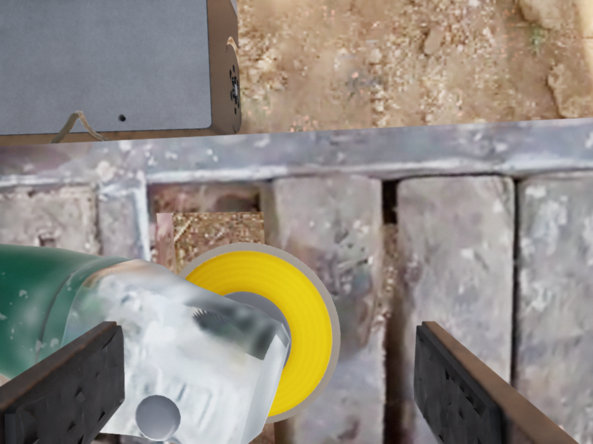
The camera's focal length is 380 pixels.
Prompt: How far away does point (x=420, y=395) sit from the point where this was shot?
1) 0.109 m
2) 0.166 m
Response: 1)

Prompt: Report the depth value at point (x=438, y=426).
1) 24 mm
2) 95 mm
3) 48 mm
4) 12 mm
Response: 2)

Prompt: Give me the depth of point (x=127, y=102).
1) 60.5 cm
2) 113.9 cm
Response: 1)

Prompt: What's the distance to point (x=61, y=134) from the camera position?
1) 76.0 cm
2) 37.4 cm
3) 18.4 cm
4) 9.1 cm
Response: 2)

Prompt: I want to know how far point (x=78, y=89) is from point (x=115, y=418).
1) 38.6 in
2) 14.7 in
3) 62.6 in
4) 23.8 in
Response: 4)

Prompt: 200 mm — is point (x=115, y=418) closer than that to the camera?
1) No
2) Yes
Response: 2)

